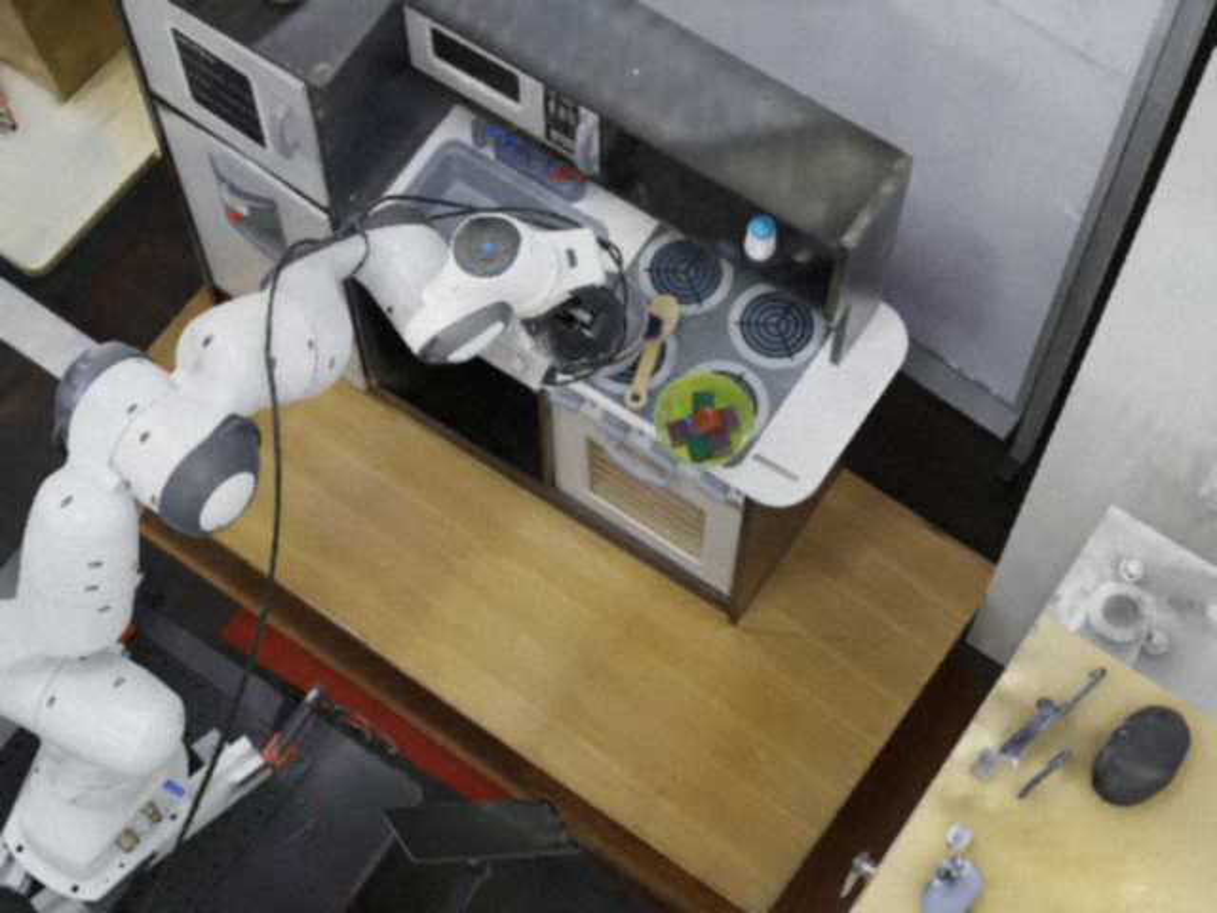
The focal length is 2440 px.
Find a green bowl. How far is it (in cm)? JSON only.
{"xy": [731, 394], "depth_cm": 292.4}
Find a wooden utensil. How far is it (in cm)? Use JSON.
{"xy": [670, 312], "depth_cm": 298.6}
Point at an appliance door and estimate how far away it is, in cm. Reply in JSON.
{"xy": [175, 65], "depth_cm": 289.4}
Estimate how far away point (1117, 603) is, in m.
2.463
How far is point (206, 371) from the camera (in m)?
2.282
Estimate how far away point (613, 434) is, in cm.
299.2
